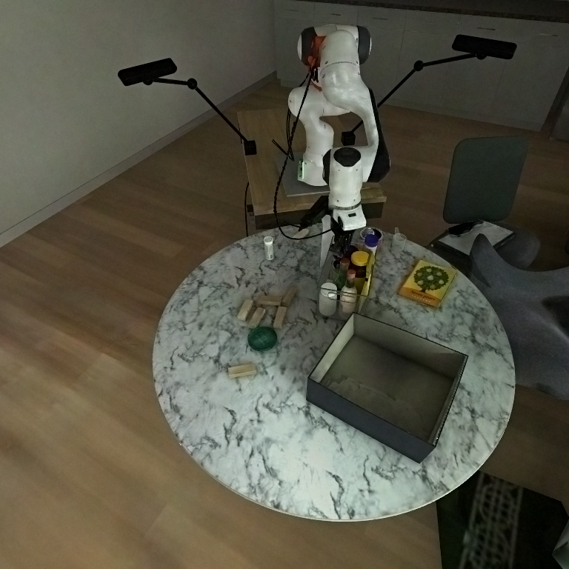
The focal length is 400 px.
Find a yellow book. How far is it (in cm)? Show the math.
Location: (434, 283)
Opposite edges: (408, 274), (447, 290)
Apparent size = √((447 − 408)² + (290 − 274)²) = 42 px
True size ≈ 13.4 cm
Depth = focal length × true size / apparent size = 400 × 13.4 / 42 = 127.6 cm
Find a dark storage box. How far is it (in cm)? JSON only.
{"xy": [370, 375], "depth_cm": 108.8}
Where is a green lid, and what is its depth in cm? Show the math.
Location: (265, 338)
Opposite edges: (247, 338), (276, 338)
Apparent size = 276 − 247 = 29 px
True size ≈ 8.8 cm
Depth = focal length × true size / apparent size = 400 × 8.8 / 29 = 121.4 cm
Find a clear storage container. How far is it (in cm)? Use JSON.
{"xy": [336, 310], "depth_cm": 120.5}
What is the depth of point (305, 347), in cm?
116.2
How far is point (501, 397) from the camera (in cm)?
103.5
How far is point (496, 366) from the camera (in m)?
1.100
